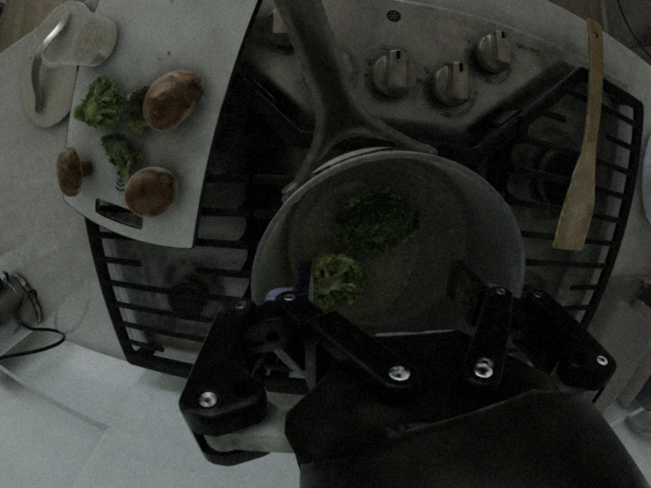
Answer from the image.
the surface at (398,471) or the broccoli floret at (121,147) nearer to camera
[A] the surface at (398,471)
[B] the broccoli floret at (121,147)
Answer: A
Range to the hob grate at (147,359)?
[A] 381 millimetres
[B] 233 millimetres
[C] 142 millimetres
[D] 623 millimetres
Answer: A
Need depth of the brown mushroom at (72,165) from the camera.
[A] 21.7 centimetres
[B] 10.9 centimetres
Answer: A
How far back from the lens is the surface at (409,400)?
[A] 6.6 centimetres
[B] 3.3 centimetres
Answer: A
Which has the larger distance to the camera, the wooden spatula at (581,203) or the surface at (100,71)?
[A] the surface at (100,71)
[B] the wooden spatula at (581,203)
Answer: B
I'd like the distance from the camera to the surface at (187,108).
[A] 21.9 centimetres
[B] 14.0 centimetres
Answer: A
